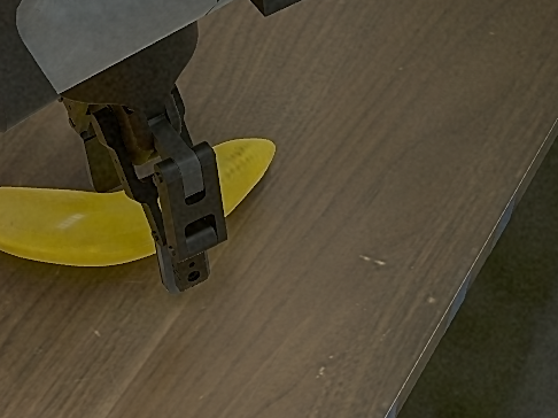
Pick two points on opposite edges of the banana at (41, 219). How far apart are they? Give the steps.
Actual size ≈ 3.5 cm
Opposite edges: (34, 260), (47, 188)
Size in the image = sqrt((47 - 34)^2 + (260 - 188)^2) = 73 px
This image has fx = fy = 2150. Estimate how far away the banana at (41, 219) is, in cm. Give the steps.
Distance from the camera = focal length * actual size / size in the image = 2150 * 3.5 / 73 = 103.1 cm
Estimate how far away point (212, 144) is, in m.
1.108
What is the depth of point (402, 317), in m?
1.024
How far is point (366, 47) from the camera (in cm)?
117.1
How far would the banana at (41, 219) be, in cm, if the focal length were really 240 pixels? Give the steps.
Distance from the camera = focal length * actual size / size in the image = 240 * 3.5 / 73 = 11.5 cm
